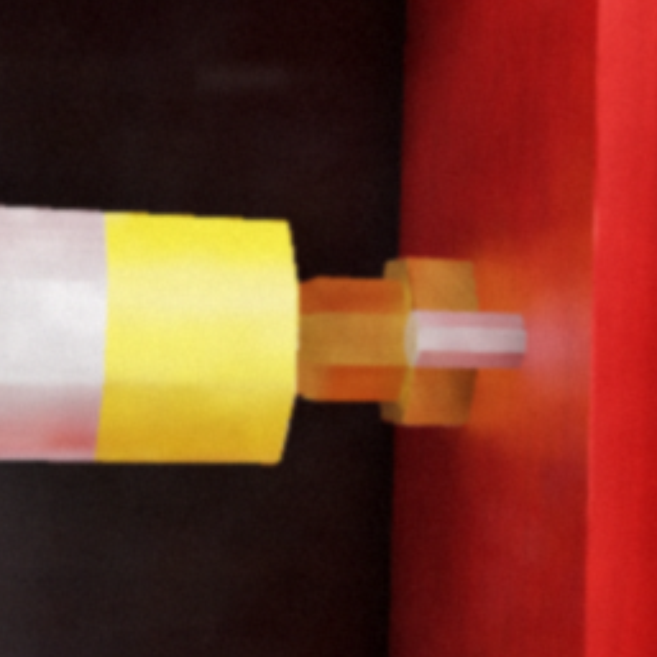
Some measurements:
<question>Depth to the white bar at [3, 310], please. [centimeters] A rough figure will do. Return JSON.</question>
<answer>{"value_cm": 16}</answer>
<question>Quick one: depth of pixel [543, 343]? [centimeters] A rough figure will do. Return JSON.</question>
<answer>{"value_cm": 18}</answer>
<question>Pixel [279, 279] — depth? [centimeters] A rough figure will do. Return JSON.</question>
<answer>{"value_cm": 16}</answer>
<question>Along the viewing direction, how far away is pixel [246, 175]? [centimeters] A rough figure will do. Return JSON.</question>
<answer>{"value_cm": 24}</answer>
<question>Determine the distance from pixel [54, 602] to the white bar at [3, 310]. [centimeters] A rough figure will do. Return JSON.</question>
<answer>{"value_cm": 8}</answer>
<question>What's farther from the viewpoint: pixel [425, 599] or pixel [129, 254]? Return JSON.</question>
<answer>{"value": "pixel [425, 599]"}</answer>
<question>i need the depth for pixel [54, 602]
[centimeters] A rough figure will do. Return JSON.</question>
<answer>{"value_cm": 23}</answer>
